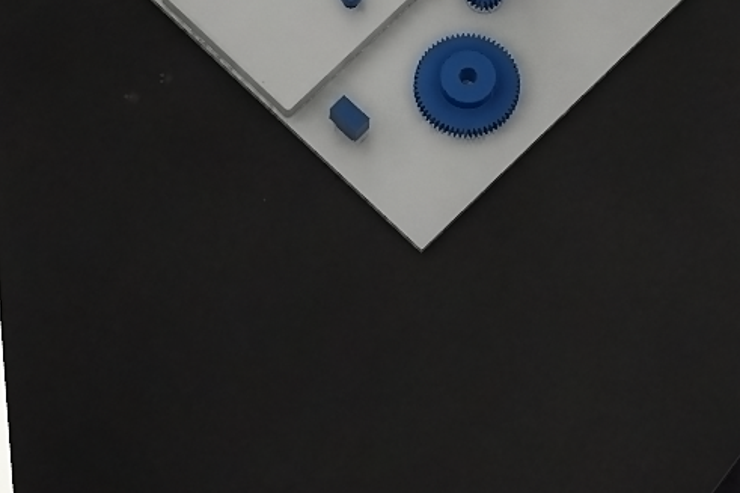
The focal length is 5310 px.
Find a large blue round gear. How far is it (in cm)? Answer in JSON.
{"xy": [463, 101], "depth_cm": 310.4}
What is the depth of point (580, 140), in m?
3.129
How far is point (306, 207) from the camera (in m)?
3.100
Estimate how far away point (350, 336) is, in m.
3.072
